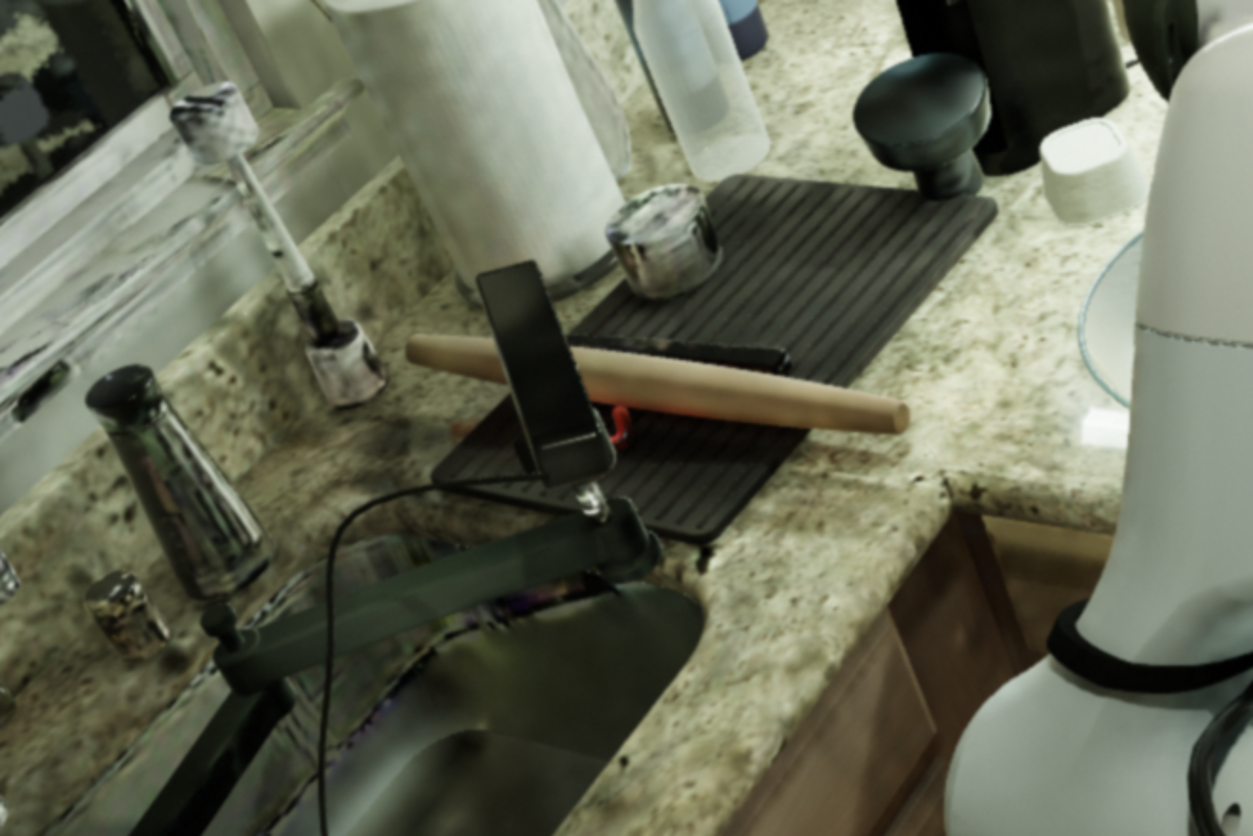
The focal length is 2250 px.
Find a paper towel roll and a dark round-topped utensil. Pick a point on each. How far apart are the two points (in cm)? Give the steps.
Paper towel roll: at (535, 152), depth ≈ 185.3 cm
Dark round-topped utensil: at (941, 103), depth ≈ 179.3 cm
Difference across the image ≈ 33.5 cm
Depth difference = 185.3 − 179.3 = 6.0 cm
Straight-line distance = √(difference across the image² + depth difference²) = √(33.5² + 6.0²) = 34.0 cm
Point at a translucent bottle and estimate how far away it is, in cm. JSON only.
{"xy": [694, 54], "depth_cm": 192.5}
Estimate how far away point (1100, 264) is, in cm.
172.8
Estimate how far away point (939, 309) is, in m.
1.742
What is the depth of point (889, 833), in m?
1.636
